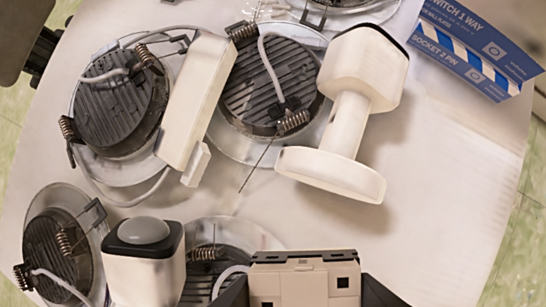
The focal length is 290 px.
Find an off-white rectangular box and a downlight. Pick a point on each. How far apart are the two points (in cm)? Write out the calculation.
Off-white rectangular box: at (315, 280), depth ≈ 9.8 cm
Downlight: at (64, 265), depth ≈ 16.4 cm
Offset across the image ≈ 17.2 cm
Depth offset = 16.4 - 9.8 = 6.6 cm
Straight-line distance = √(offset across the image² + depth offset²) = √(17.2² + 6.6²) = 18.4 cm
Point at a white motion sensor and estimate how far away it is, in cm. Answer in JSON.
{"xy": [379, 76], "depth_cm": 15.6}
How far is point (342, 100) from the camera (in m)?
0.17
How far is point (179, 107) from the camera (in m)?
0.16
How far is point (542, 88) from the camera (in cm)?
56.8
